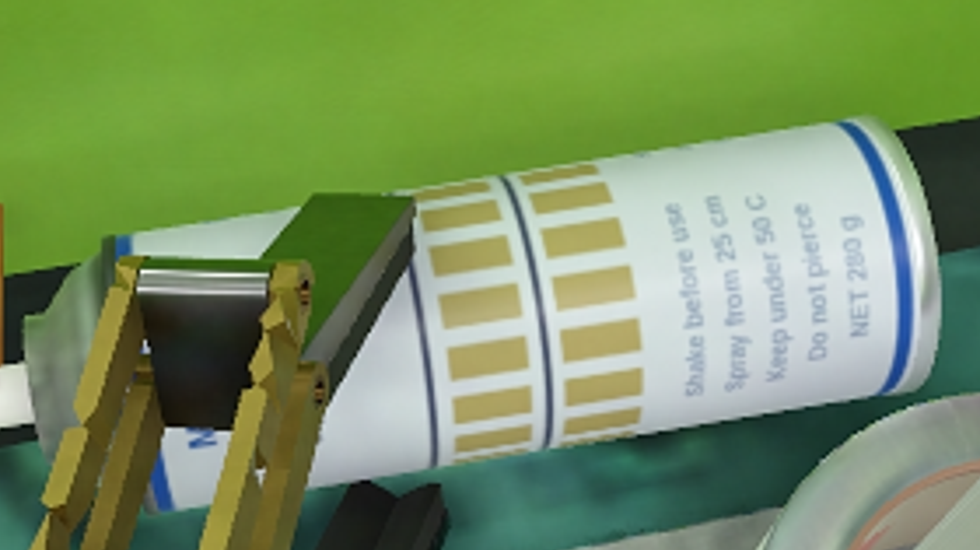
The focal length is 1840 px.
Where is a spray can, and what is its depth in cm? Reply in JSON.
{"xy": [740, 327], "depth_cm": 37.2}
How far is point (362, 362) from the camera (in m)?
0.37
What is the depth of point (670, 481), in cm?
41.5
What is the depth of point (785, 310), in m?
0.37
